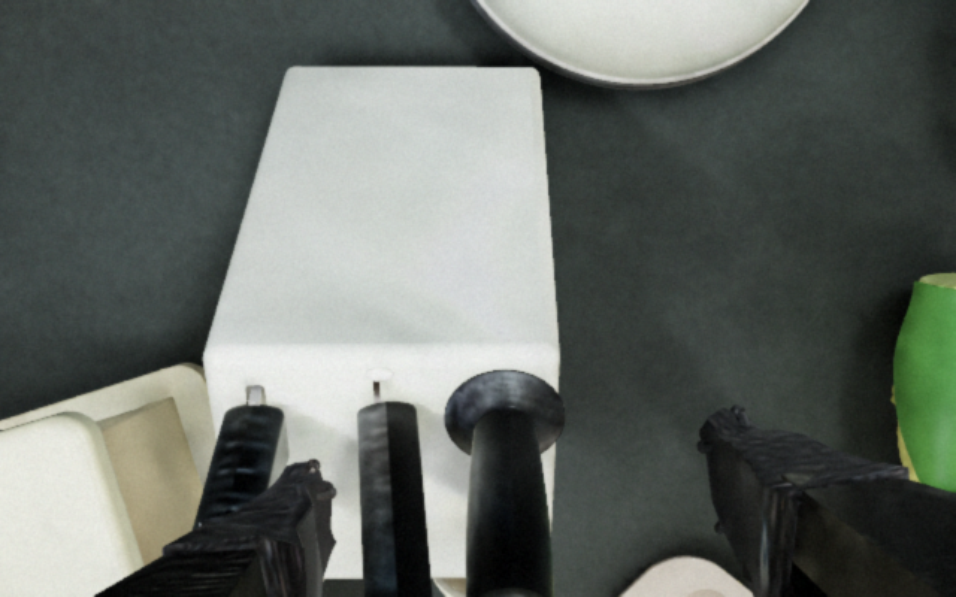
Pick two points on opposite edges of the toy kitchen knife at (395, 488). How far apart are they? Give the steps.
Physical span ~ 1.2 cm
Edge pixels: (360, 490), (423, 487)
Span in the image = sqrt((423 - 360)**2 + (490 - 487)**2) = 63 px
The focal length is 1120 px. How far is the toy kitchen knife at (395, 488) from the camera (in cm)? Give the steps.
Distance from the camera = focal length * physical span / span in the image = 1120 * 1.2 / 63 = 21.3 cm
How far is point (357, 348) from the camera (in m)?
0.22
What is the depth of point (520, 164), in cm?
27.9
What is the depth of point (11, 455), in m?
0.24
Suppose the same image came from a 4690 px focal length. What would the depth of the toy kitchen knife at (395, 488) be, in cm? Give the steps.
Distance from the camera = focal length * physical span / span in the image = 4690 * 1.2 / 63 = 89.3 cm
